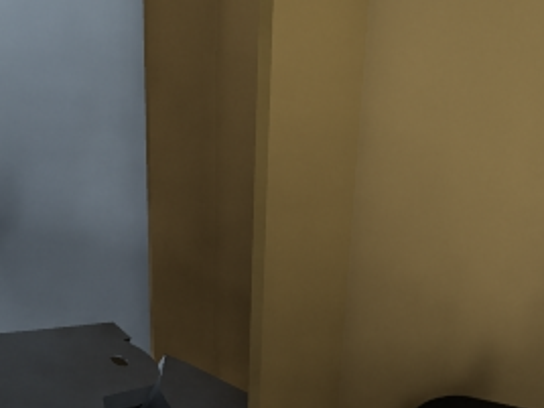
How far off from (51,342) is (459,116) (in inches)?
2.81

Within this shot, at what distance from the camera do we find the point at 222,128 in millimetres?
174

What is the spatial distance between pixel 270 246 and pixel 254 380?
0.021 meters

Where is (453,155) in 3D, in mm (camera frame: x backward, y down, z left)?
(-96, -7, -28)

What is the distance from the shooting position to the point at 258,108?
3.40 inches

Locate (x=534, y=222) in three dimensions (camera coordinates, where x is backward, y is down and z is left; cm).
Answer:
(-9.8, 0.3, -4.2)

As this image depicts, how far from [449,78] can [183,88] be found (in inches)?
3.45

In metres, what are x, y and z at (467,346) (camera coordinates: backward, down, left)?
(-0.104, 0.024, -0.033)

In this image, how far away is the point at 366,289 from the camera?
102mm

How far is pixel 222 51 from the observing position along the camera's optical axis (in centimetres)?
16.9

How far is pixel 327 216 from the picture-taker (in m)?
0.095

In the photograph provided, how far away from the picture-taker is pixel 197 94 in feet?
0.556

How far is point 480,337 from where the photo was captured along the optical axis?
0.104 metres

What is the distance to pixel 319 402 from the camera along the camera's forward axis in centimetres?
10.4

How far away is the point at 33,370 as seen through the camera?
10.0 cm

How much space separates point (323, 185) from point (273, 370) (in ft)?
0.092
